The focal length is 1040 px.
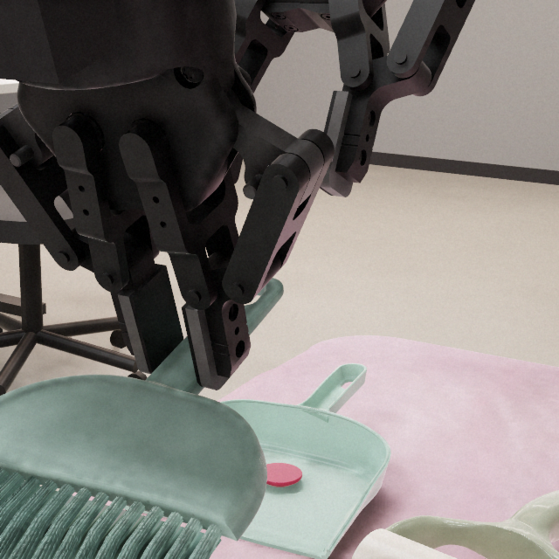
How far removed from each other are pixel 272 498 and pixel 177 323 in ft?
0.911

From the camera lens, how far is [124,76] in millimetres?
289

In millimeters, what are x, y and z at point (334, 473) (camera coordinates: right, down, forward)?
(36, 127, 679)

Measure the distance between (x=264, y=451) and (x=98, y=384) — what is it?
349mm

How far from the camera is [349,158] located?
398 mm

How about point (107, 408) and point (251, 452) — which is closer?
point (251, 452)

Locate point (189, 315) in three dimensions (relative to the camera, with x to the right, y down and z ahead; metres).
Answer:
(-0.031, 0.013, 0.358)

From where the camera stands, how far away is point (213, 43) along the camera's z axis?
301 millimetres

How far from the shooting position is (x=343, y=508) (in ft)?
2.075

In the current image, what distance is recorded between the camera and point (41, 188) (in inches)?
14.34

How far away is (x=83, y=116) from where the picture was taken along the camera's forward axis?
0.329 m

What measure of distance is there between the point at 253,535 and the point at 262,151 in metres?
0.341

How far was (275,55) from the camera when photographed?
1.467 ft

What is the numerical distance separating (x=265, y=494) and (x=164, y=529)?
341 mm

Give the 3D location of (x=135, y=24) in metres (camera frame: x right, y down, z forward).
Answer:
(-0.039, -0.069, 0.283)

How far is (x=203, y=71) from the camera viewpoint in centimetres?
30.1

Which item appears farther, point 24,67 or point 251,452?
point 251,452

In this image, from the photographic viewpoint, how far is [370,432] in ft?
2.214

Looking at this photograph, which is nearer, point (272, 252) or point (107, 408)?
point (272, 252)

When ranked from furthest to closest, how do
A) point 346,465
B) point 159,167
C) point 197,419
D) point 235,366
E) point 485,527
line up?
point 346,465 > point 485,527 > point 235,366 > point 197,419 > point 159,167

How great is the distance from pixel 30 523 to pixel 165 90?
0.473ft

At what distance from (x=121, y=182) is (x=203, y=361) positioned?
7.1 cm

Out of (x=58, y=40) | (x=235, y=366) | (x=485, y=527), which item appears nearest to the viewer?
(x=58, y=40)
